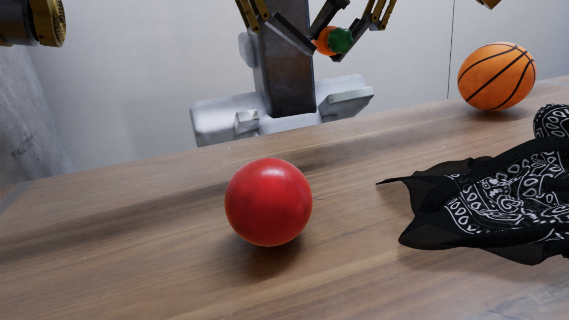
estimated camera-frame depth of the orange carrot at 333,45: 0.43 meters.
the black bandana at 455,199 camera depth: 0.30 meters.
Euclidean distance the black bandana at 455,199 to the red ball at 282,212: 0.16 meters.
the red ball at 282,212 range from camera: 0.26 meters.
